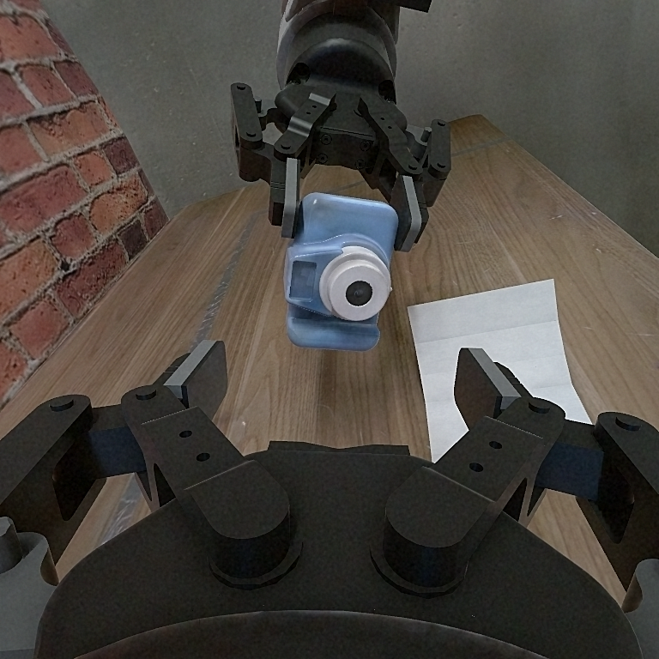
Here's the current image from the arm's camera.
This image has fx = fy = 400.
viewer distance to the surface at (350, 538) ... 7 cm.
the surface at (495, 105) camera depth ... 87 cm.
farther item, the surface at (640, 145) vs the surface at (641, 578) ... The surface at (640, 145).
the surface at (148, 453) camera distance ... 9 cm.
